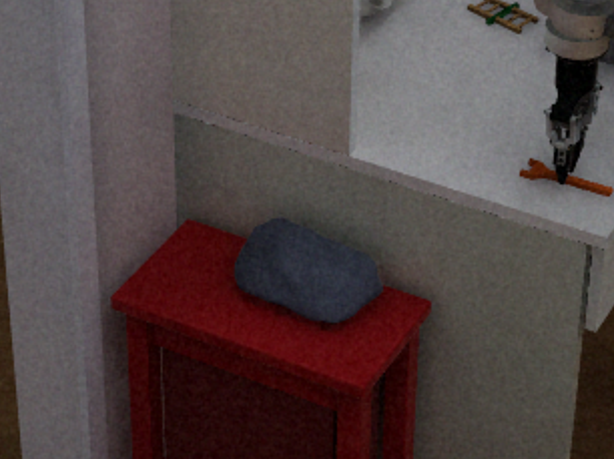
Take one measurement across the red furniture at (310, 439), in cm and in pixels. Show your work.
Real size: about 36.9 cm
Endpoints: (130, 425), (413, 448)
Apparent size = sqrt((413 - 130)^2 + (448 - 425)^2) = 284 px
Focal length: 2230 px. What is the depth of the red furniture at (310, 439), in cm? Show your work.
Depth = focal length * real size / apparent size = 2230 * 36.9 / 284 = 289.7 cm
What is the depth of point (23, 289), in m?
2.793
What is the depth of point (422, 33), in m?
2.973
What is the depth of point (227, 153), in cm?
283.1
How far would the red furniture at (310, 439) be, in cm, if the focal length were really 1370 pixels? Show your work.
Depth = focal length * real size / apparent size = 1370 * 36.9 / 284 = 178.0 cm
